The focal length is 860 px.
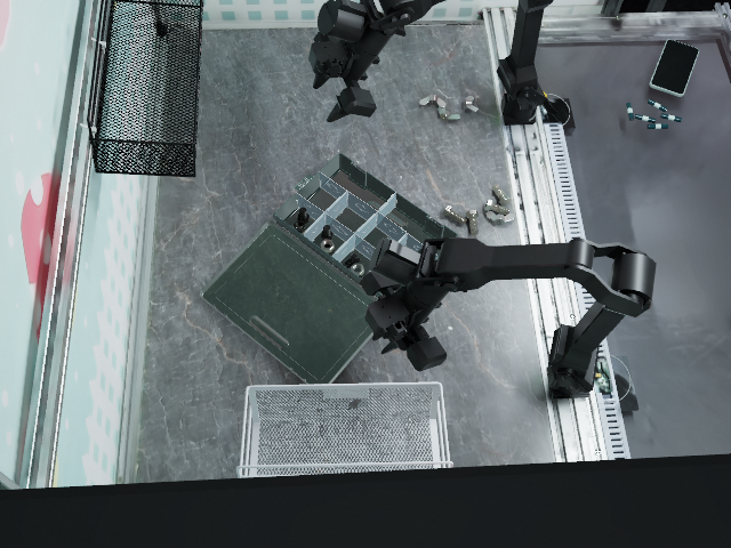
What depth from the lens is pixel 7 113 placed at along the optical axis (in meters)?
1.049

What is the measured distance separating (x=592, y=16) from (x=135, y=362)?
126.8cm

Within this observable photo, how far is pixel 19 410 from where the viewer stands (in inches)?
40.62

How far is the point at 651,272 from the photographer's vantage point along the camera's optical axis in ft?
3.851

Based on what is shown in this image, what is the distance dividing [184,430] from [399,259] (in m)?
0.490

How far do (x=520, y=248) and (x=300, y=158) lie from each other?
0.665 m

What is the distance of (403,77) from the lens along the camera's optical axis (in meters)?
1.859

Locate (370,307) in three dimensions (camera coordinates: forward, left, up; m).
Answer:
(1.333, -0.008, -0.052)

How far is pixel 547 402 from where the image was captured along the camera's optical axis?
150.1cm

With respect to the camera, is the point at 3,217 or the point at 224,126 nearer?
the point at 3,217

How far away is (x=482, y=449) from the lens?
145.3 centimetres

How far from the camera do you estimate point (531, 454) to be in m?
1.450

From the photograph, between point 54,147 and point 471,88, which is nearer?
point 54,147

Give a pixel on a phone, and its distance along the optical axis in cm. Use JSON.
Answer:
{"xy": [671, 67], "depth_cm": 187.5}

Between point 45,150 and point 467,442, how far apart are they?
816 mm

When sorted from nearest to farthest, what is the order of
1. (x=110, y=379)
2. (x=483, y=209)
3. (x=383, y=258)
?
(x=383, y=258), (x=110, y=379), (x=483, y=209)

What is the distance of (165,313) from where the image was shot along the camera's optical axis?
156.3 centimetres

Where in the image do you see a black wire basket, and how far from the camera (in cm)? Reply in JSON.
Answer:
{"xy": [95, 142], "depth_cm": 123.2}

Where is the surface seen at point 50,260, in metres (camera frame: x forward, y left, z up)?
(1.125, 0.413, 0.017)

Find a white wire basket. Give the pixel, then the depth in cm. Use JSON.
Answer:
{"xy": [361, 393], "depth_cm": 109.7}
